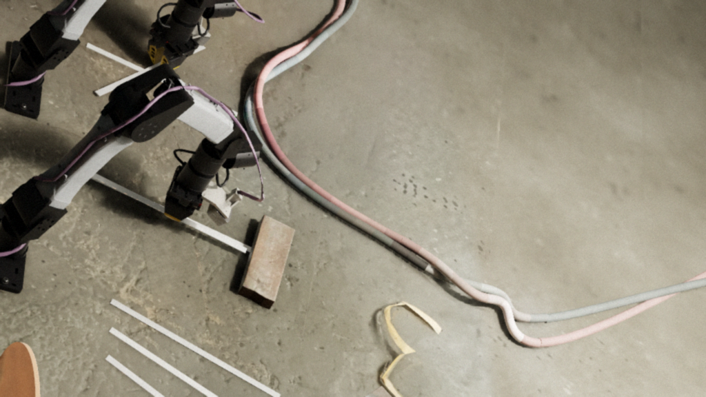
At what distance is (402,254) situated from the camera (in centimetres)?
398.3

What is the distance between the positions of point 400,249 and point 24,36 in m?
0.88

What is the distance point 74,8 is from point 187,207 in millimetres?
444

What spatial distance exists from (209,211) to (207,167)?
0.359ft

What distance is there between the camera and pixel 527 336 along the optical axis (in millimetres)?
3962

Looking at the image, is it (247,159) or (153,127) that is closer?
(153,127)

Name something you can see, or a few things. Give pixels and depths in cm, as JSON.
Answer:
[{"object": "straight strip", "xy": [156, 394], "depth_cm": 344.6}, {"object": "pink hose", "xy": [555, 340], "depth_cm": 400.1}, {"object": "grey hose", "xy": [678, 289], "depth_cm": 430.0}, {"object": "flat white strip", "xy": [154, 205], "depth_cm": 373.5}, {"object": "reddish-brown rectangular block", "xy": [267, 232], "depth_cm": 382.3}]

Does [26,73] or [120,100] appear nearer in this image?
[120,100]

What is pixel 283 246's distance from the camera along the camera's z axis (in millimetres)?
3817

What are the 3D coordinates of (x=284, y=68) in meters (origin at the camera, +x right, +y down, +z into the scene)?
(-0.150, -0.284, 4.209)

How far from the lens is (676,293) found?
4.32 meters

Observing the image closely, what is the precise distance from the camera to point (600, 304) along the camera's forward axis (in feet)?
13.60

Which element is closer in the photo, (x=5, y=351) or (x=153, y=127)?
(x=5, y=351)

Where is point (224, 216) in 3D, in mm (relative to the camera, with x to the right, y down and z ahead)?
(-246, 34, 3688)

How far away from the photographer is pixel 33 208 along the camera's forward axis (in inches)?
134.94

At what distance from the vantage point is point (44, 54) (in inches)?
147.97

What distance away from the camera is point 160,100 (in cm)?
336.2

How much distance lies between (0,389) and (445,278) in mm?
1249
